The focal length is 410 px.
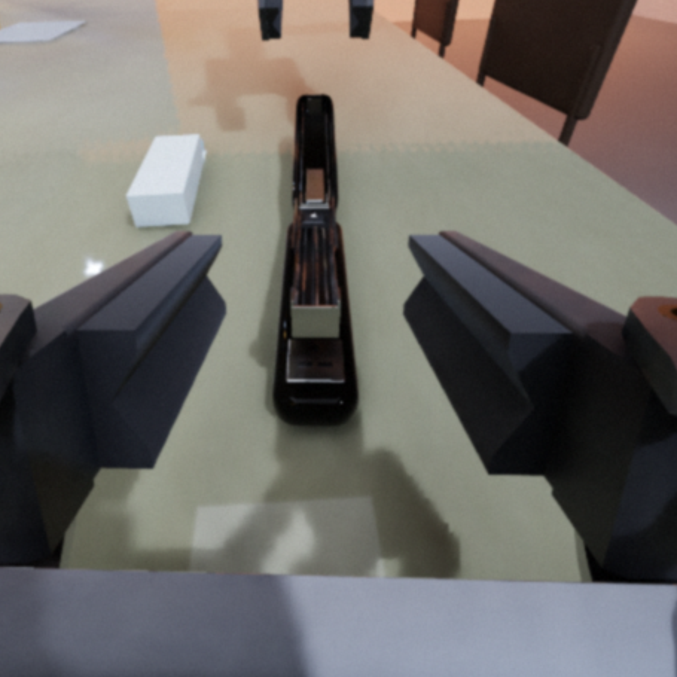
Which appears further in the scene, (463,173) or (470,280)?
(463,173)

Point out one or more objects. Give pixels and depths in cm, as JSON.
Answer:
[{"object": "black stapler", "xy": [323, 301], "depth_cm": 13.9}, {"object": "chair", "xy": [545, 54], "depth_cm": 85.6}, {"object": "white box", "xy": [179, 161], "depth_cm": 21.5}, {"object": "white paper sheet", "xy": [46, 33], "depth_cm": 57.2}]

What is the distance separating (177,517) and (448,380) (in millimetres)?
86

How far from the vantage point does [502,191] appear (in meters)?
0.248

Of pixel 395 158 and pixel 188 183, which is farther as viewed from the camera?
pixel 395 158

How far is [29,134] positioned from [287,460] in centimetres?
35.2

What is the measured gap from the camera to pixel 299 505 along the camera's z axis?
0.124 meters

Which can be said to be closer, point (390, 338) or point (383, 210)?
point (390, 338)

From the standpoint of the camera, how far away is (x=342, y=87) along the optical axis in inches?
15.25

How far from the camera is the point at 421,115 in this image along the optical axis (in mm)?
334

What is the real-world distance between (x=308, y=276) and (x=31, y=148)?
0.285 m

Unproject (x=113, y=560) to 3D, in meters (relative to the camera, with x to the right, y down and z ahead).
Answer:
(-0.059, 0.054, 0.112)

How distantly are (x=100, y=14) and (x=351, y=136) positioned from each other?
91.0 centimetres

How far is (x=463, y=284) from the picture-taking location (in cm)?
6.9

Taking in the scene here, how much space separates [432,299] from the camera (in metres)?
0.096

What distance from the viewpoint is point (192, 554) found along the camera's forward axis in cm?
11.5

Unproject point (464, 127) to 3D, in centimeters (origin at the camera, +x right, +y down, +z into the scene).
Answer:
(10.2, -17.7, 31.7)

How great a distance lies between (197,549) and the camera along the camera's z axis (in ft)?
0.379
